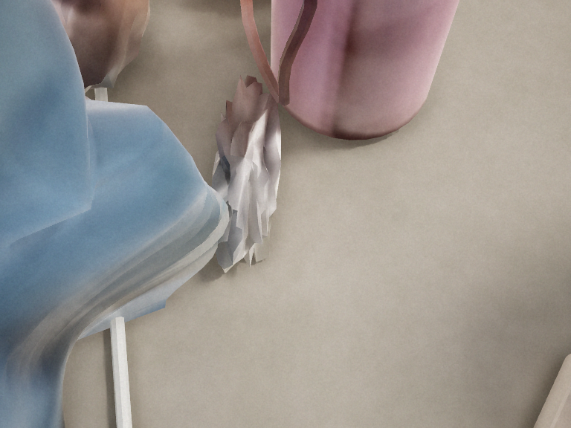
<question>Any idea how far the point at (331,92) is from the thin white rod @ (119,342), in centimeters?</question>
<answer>13.8 centimetres.</answer>
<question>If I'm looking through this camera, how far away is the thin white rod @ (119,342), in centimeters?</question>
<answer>30.6 centimetres.</answer>
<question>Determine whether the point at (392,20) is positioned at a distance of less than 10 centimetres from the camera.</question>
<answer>No.</answer>
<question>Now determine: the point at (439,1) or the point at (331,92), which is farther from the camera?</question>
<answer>The point at (331,92).</answer>
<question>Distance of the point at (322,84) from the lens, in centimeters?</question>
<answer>32.0 centimetres.</answer>
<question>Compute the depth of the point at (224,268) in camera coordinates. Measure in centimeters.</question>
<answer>31.6 centimetres.</answer>
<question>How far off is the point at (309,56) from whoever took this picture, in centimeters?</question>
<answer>30.9 centimetres.</answer>
